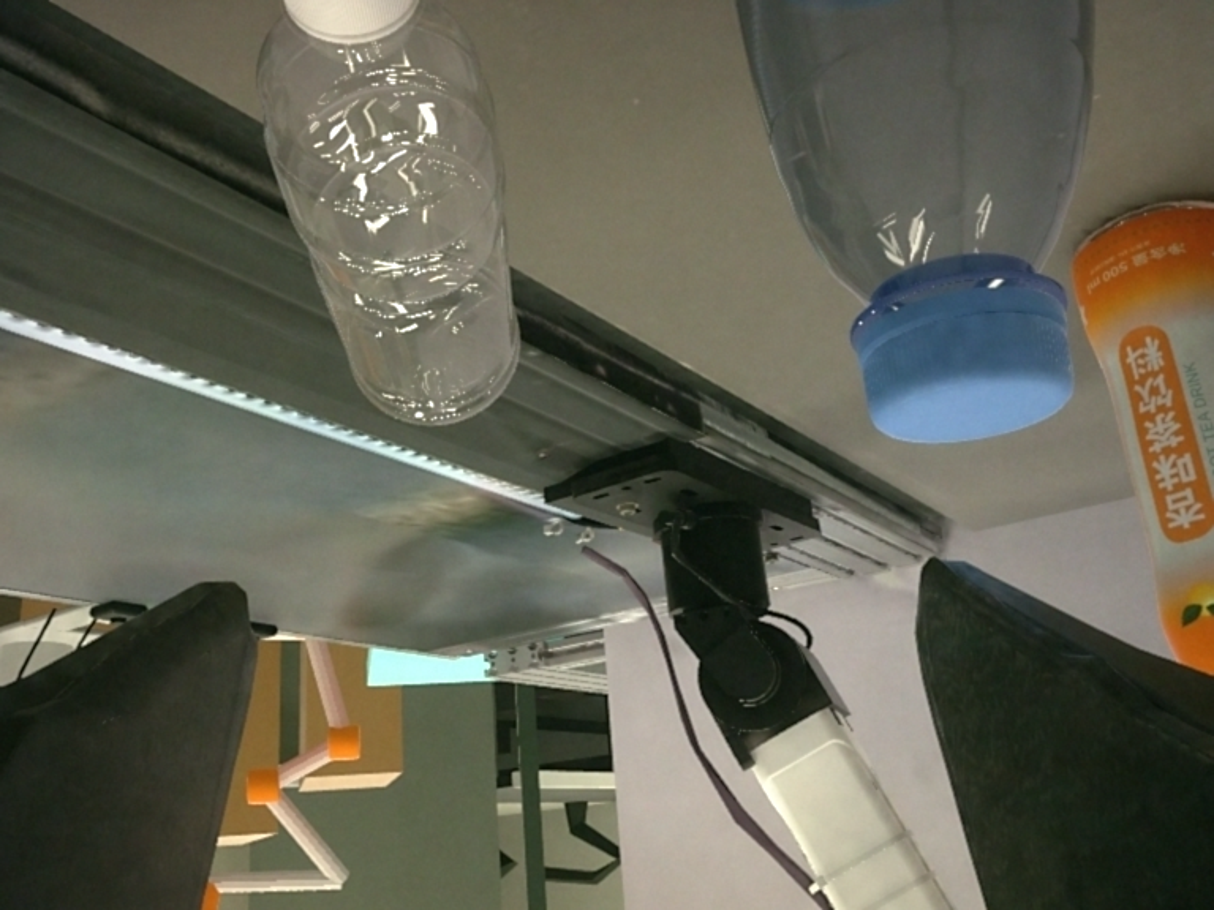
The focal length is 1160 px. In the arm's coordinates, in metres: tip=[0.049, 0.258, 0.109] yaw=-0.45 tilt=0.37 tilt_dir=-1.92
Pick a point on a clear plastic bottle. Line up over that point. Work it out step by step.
Clear plastic bottle: at (433, 304)
Spot straight below the gripper: above the picture
Gap right in the picture: about -0.035 m
Gap up in the picture: about -0.172 m
Picture right, in the arm's axes = (cos(yaw), sin(yaw)) = (cos(-0.45), sin(-0.45)) = (0.900, -0.435)
Picture up, in the arm's axes = (-sin(yaw), cos(yaw)) = (0.435, 0.900)
Move = gap right * picture right + gap up * picture up = -0.035 * (0.900, -0.435) + (-0.172) * (0.435, 0.900) = (-0.106, -0.140) m
Goal = tip + move = (0.049, 0.258) + (-0.106, -0.140) = (-0.057, 0.118) m
Distance to move = sqrt((-0.106)^2 + (-0.140)^2) = 0.176 m
Lined up before the move (within 0.02 m)? 0.176 >= 0.02, so no
